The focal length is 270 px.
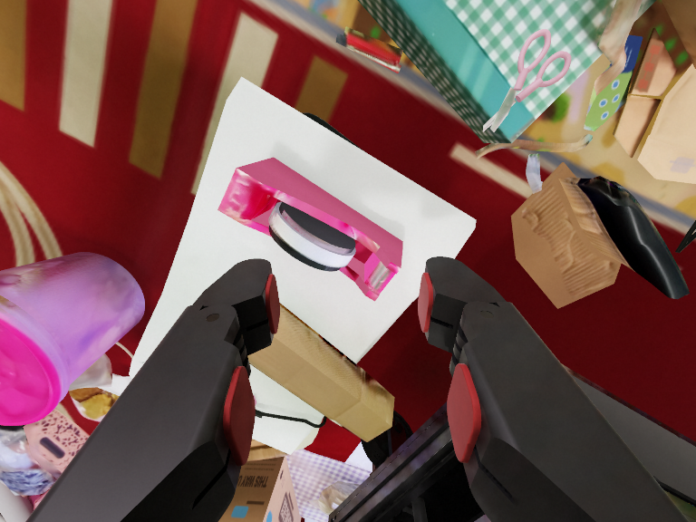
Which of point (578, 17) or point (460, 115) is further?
point (460, 115)

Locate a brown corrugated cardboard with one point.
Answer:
(587,271)

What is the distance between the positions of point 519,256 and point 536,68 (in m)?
0.33

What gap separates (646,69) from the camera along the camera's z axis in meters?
0.41

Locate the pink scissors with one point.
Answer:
(542,32)

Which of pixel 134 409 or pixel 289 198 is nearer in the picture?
pixel 134 409

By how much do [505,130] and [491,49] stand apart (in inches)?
3.85

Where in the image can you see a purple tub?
(40,298)

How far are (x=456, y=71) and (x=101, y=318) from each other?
724mm

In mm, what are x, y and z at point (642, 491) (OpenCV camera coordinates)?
(74, 58, 68)

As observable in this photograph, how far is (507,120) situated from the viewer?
358mm

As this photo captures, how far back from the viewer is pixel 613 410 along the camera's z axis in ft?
0.99

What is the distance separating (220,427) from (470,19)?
0.46m

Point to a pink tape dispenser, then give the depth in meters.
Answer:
[251, 195], 0.229 meters

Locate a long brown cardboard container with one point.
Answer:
(332, 371)

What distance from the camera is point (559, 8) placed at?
31.2 centimetres

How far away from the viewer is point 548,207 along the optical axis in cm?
49.8

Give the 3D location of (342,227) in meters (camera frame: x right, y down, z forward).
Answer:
(-0.006, -0.033, 0.265)

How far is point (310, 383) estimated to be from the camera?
35.7 cm

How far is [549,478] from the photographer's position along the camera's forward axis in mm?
70

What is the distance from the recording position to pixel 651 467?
0.23m

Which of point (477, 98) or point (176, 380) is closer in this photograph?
point (176, 380)
